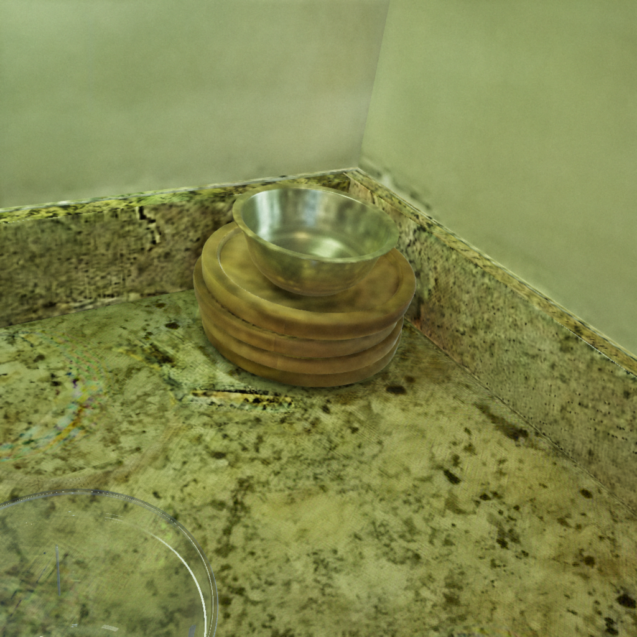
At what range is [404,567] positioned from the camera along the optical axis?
0.504 metres

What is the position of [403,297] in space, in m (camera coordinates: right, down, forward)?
(0.072, -0.018, 0.642)

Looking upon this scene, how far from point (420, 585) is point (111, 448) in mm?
240

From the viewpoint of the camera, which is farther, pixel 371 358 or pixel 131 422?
pixel 371 358

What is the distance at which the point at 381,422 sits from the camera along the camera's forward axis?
624mm

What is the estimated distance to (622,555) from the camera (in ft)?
1.781

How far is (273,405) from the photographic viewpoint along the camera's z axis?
62.1 cm

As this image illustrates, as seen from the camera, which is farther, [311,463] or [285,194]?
[285,194]

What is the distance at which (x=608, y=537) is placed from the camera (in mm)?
556

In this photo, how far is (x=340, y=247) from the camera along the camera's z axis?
68.1cm

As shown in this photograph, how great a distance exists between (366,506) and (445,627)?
4.10 inches

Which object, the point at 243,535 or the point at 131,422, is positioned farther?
the point at 131,422

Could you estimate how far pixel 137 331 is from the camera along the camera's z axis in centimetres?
67.7

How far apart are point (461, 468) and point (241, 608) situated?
0.713ft

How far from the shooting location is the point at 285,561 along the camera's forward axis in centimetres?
49.3

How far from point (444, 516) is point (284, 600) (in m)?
0.142

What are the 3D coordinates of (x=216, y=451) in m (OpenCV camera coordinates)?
(-0.077, 0.100, 0.567)
